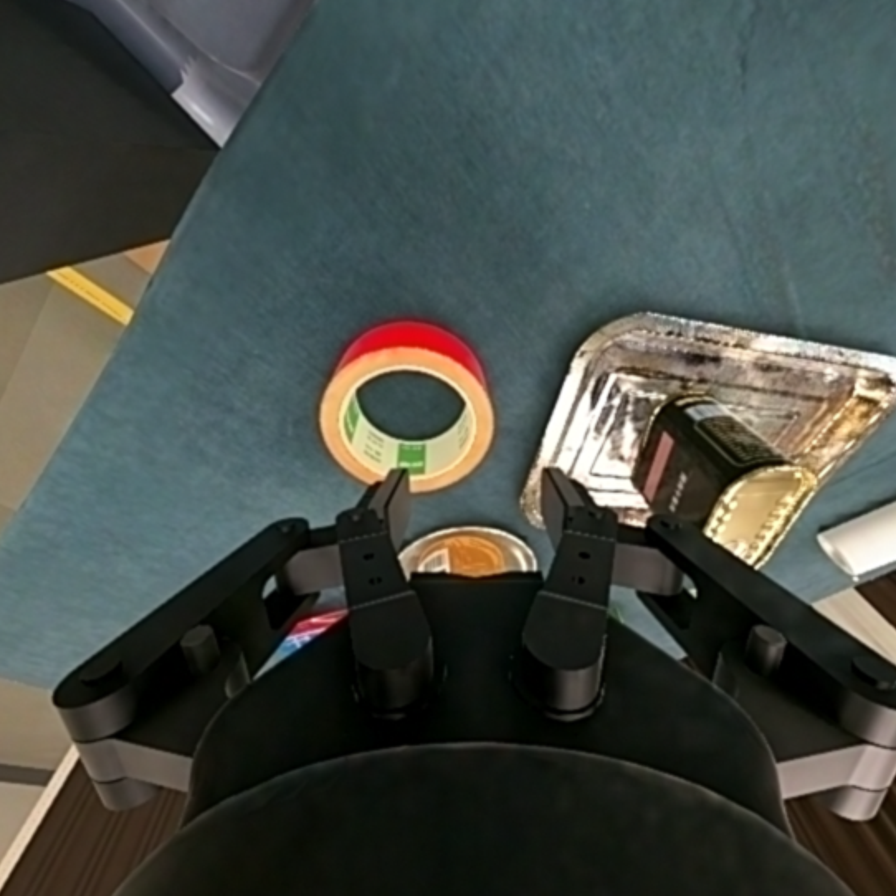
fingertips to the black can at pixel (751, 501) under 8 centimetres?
Nope
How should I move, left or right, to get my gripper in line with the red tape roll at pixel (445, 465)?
Left
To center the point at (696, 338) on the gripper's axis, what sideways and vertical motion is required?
14 centimetres to the right; 6 centimetres up
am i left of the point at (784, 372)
Yep
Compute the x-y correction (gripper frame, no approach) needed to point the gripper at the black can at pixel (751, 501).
16 centimetres to the right; 3 centimetres down
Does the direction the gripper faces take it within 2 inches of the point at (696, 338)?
Nope
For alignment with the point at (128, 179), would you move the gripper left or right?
Left
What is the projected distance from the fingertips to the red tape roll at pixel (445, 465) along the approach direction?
9 centimetres
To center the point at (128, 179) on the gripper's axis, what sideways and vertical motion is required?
30 centimetres to the left; 18 centimetres up
